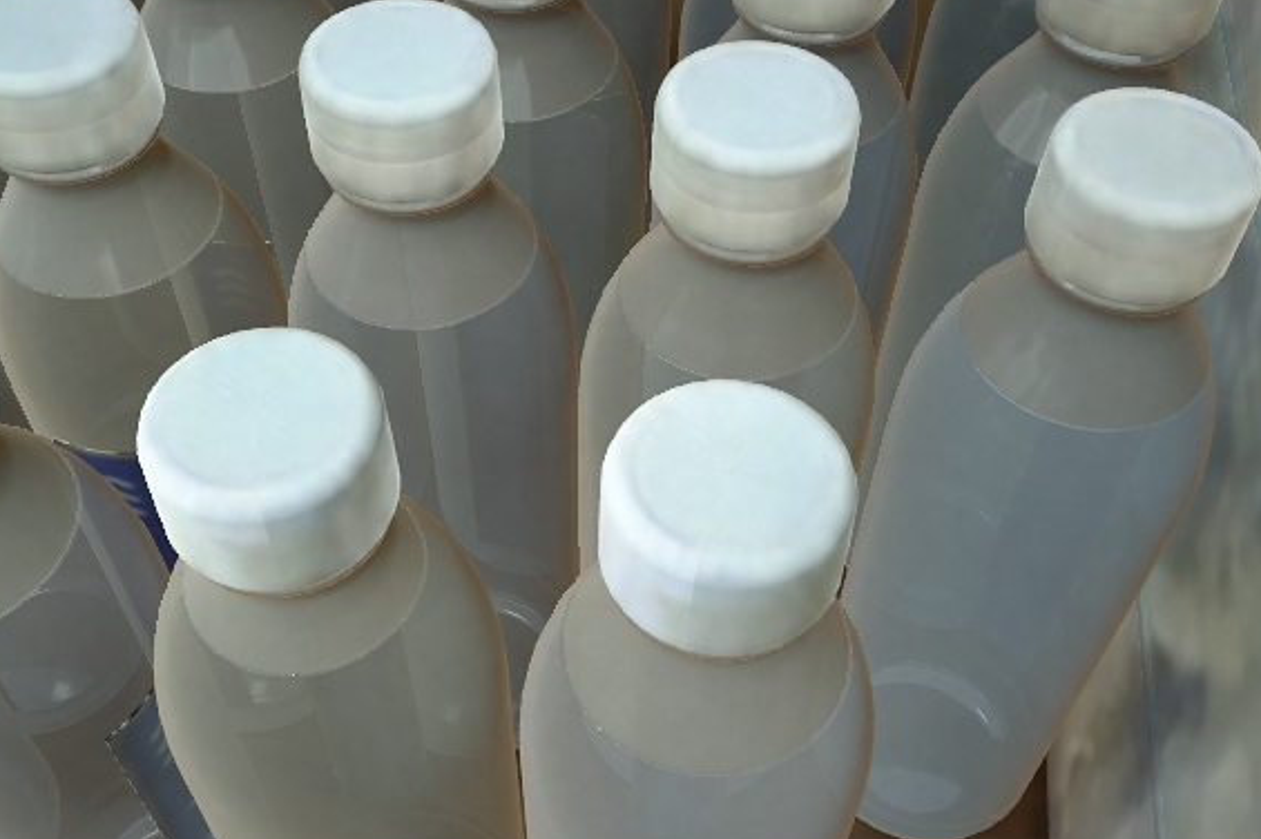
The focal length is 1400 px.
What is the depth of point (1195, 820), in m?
0.254
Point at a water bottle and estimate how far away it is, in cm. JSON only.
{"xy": [1070, 509], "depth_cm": 23.8}
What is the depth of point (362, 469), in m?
0.175
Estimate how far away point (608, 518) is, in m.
0.171
